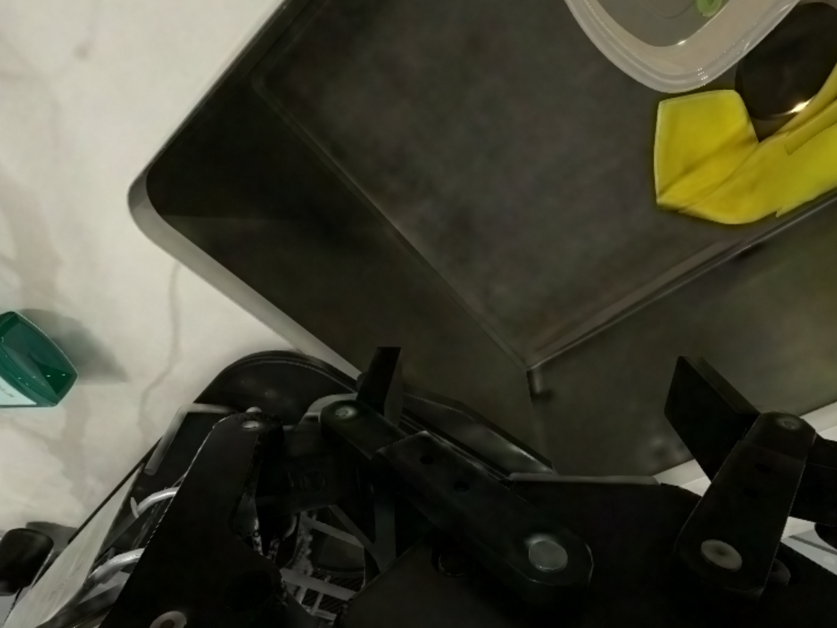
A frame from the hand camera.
Relative to the end effector, the surface at (47, 80) falls on the left.
Along where the gripper points, the separation between its tips and the yellow rubber glove seen at (723, 183) is thirty-four centimetres.
The gap between the jaw tips and the surface at (482, 94) is about thirty-four centimetres.
In the gripper's frame, the surface at (47, 80) sits relative to its pointing line, up or down, at nine centimetres up.
Relative to the jaws, the side-to-side position of the yellow rubber glove seen at (723, 183) is twenty-two centimetres right.
Counting only the direction the gripper points, the surface at (523, 249) is ahead of the jaw tips by thirty-six centimetres.
